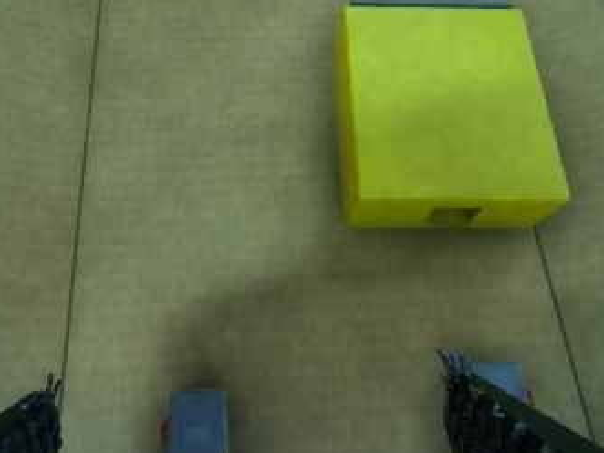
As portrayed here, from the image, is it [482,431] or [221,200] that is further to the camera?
[221,200]

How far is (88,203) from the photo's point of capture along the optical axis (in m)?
0.16

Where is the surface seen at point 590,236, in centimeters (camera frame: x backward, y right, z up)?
(-16.2, 9.1, -0.3)

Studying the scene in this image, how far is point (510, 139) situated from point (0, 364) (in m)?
0.16

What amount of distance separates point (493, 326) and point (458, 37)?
9.3cm

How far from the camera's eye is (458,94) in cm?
15.6

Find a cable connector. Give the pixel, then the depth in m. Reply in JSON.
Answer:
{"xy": [188, 410], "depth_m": 0.126}

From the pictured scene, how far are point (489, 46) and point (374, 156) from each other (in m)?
0.06

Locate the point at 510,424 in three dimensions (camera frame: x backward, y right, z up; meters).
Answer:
(-0.077, 0.031, -0.030)

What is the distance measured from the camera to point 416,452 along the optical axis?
0.460 ft

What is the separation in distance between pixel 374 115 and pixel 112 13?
11.3 centimetres

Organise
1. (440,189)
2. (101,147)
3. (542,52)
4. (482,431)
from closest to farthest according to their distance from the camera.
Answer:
(482,431), (440,189), (101,147), (542,52)

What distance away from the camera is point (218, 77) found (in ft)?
0.59

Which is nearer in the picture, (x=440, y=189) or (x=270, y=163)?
(x=440, y=189)

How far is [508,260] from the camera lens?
0.537 feet

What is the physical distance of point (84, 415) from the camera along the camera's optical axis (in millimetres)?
135

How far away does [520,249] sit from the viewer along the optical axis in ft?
0.54

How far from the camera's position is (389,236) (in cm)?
16.3

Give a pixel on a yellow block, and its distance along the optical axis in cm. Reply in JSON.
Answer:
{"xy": [427, 95], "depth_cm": 15.5}
